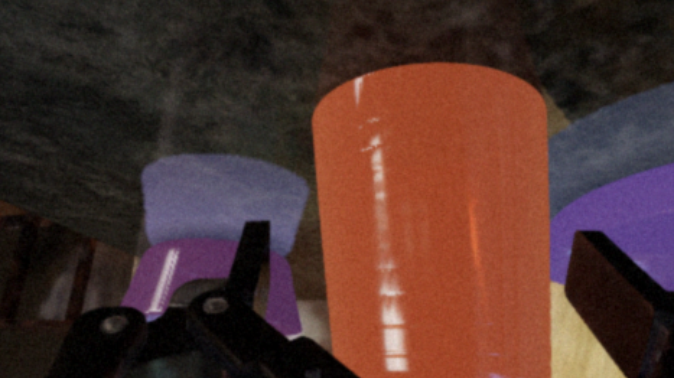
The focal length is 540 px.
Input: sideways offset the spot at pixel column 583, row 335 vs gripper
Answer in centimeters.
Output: 15.2 to the right
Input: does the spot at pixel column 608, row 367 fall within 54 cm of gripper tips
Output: yes
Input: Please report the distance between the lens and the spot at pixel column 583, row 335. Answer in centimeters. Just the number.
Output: 36.4
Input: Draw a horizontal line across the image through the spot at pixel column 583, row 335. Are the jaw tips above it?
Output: yes
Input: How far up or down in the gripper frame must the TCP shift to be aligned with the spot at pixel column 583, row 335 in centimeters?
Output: 16.1 down
